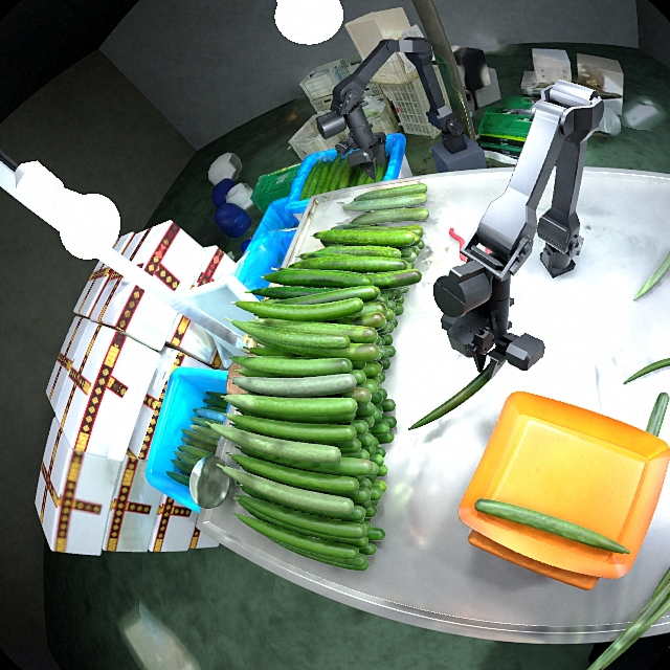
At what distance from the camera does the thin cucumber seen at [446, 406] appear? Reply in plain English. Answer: The camera sees the thin cucumber seen at [446, 406] at a depth of 0.52 m.
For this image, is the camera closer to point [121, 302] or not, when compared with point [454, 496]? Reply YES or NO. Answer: NO
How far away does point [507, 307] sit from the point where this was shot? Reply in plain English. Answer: Point [507, 307] sits 0.42 m from the camera.
